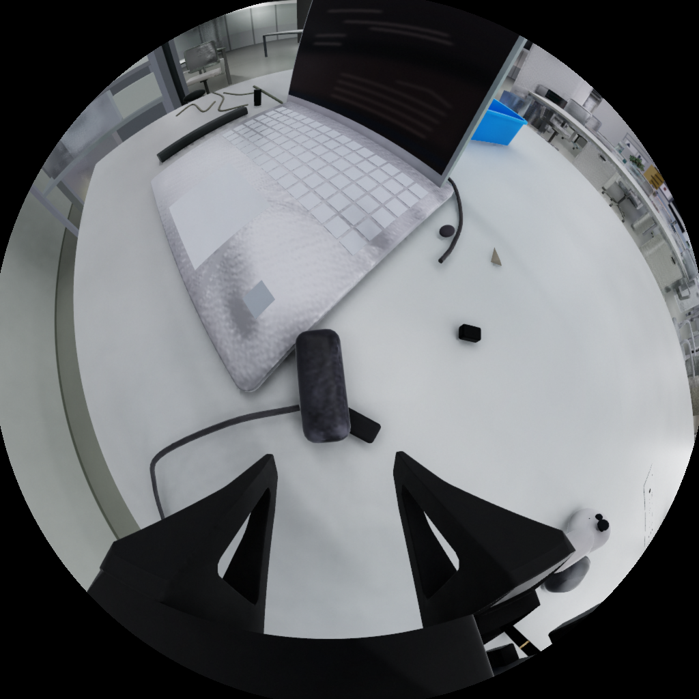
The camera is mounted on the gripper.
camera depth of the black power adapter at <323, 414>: 5.4 inches
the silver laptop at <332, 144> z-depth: 9.5 inches
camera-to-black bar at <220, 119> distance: 10.4 inches
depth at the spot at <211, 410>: 6.7 inches
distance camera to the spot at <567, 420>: 7.3 inches
